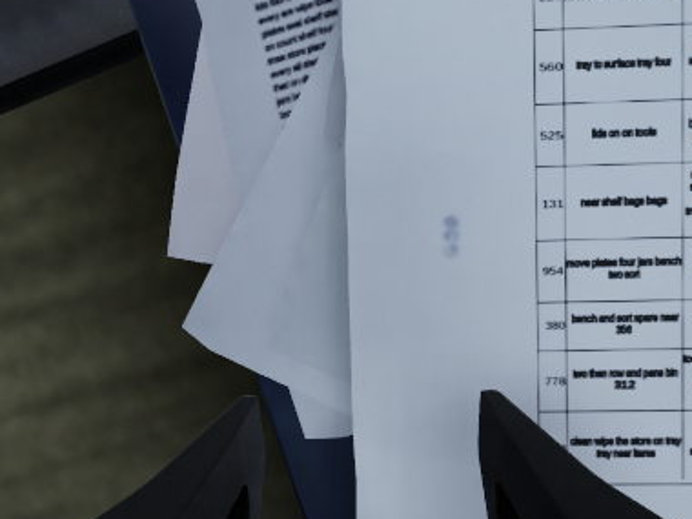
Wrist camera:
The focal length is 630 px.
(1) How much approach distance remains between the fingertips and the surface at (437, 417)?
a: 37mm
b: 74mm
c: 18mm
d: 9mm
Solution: a
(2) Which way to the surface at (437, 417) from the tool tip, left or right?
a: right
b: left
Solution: a
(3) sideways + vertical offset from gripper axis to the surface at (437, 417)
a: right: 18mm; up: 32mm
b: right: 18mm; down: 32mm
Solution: b
